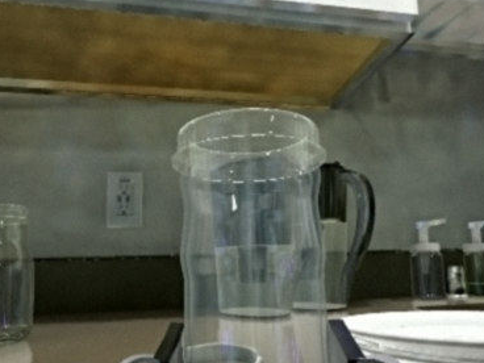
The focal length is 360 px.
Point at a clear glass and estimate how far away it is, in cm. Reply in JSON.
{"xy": [238, 229], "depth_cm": 13.5}
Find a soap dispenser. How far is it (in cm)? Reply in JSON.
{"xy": [422, 259], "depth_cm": 75.1}
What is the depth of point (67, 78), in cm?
71.0
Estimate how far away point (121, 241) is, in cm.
73.2
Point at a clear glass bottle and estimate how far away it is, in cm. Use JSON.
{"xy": [5, 266], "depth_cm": 42.1}
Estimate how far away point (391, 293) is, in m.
0.800
